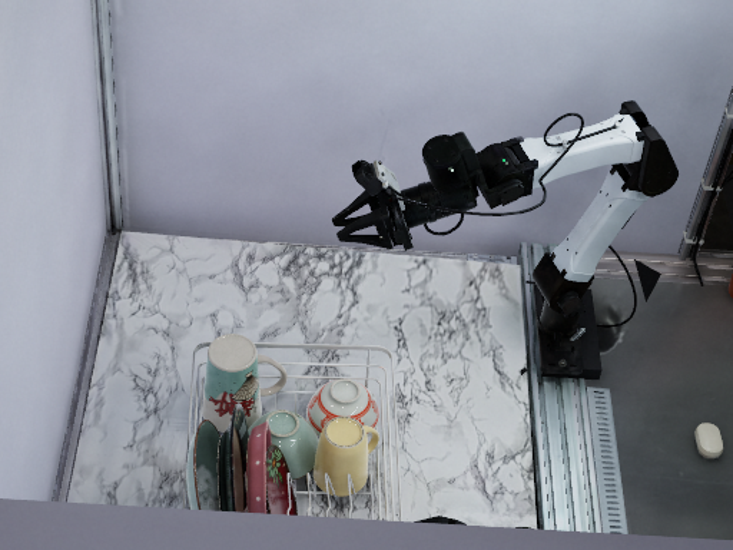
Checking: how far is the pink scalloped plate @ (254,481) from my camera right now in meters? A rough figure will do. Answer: 2.0 m
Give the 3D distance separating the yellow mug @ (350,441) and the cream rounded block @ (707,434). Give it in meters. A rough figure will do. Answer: 0.6 m
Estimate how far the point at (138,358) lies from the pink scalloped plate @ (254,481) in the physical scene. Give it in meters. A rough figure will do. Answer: 0.5 m
